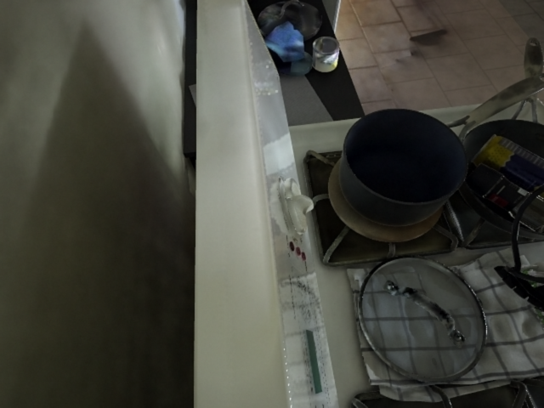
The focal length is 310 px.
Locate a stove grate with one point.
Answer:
(474, 231)

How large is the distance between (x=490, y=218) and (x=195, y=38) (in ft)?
3.388

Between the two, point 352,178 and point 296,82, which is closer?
point 352,178

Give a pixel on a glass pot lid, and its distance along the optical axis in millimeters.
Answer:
(439, 324), 417 millimeters

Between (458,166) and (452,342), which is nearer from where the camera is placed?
(452,342)

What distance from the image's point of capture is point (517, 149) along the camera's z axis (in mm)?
466

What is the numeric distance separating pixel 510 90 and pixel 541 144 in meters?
0.143

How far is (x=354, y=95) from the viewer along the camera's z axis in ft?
2.962

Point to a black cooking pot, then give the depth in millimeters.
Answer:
(384, 157), 532 millimeters

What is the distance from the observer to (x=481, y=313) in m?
0.427

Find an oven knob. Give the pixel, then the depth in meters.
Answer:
(297,216), 0.285 meters

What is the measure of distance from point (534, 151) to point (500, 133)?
62 millimetres

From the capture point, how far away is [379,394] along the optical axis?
0.403 meters

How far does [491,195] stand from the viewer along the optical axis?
0.465m

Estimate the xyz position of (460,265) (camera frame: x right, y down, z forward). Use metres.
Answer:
(0.290, 0.095, 0.482)

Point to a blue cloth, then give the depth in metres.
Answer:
(291,41), 1.006 metres

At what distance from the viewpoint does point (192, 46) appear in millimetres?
1056

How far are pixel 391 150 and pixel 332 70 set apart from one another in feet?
1.728

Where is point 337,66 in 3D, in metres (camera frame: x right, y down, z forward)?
(0.203, -0.423, 0.966)

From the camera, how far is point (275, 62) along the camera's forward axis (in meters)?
0.949

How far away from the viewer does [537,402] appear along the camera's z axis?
40.7cm

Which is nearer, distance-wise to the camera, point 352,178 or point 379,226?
point 352,178
